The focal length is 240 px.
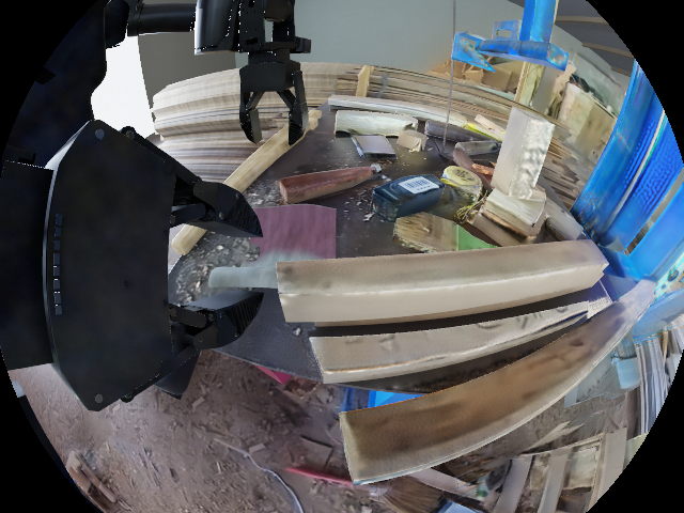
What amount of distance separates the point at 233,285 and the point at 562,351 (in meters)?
0.28

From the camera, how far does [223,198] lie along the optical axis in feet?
0.41

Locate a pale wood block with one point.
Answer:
[524, 127]

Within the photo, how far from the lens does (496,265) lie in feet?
0.50

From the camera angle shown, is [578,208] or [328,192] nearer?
[328,192]

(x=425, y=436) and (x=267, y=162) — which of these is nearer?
(x=425, y=436)

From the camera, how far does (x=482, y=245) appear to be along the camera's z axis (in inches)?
9.86

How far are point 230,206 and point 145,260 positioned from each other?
78mm

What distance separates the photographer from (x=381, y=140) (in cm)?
43.5

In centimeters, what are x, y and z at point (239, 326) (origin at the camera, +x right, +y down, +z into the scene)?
(-6.5, 4.5, 14.2)

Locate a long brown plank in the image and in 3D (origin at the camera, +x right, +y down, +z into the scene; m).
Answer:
[420, 426], at (0.046, 0.100, 0.114)

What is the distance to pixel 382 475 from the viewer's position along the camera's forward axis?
0.285 feet

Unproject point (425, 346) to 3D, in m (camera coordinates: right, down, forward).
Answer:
(0.055, 0.059, 0.147)

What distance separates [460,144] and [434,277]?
0.41 meters

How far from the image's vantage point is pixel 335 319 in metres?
0.16

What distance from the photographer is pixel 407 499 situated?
0.51m

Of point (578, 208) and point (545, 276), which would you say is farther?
point (578, 208)

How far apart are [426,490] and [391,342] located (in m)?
0.89

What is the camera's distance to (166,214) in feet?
0.23
